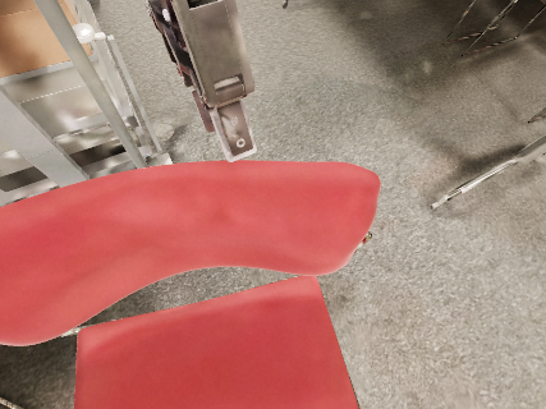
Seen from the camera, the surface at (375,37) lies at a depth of 1.57 m.
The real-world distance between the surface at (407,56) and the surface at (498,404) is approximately 1.49 m.
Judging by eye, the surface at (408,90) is 1.43 m from the camera.
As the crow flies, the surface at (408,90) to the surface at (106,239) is 1.51 m.
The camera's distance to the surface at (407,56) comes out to 1.53 m.
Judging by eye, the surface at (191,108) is 1.27 m from the camera.
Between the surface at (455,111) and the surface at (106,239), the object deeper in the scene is the surface at (455,111).
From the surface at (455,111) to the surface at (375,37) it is 0.57 m.
